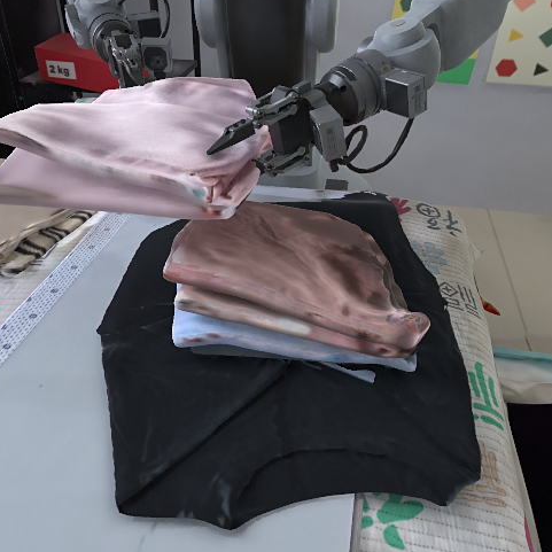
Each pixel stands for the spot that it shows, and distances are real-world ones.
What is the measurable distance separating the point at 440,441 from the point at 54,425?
37.7 centimetres

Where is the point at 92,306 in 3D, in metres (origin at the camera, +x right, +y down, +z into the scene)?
(-0.235, 0.040, 0.673)

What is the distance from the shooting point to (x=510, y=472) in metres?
0.536

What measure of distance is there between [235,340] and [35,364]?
0.230 metres

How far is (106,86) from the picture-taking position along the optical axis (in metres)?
1.445

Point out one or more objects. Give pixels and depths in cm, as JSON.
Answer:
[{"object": "striped folded garment", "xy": [25, 253], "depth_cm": 77.2}]

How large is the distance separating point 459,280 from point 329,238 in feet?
0.659

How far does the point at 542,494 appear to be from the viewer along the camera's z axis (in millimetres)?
715

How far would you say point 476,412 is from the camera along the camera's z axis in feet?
1.900

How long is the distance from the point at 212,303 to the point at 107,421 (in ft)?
0.524

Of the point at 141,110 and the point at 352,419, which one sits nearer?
the point at 352,419

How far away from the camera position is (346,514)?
45.6 centimetres

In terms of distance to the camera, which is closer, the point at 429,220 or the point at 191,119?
the point at 191,119

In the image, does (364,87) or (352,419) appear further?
(364,87)

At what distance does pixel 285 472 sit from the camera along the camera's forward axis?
48.4 centimetres

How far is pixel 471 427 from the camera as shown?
1.749 ft

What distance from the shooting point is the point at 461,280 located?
0.778 meters

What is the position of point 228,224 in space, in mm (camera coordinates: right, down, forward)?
(-62, -68, 706)
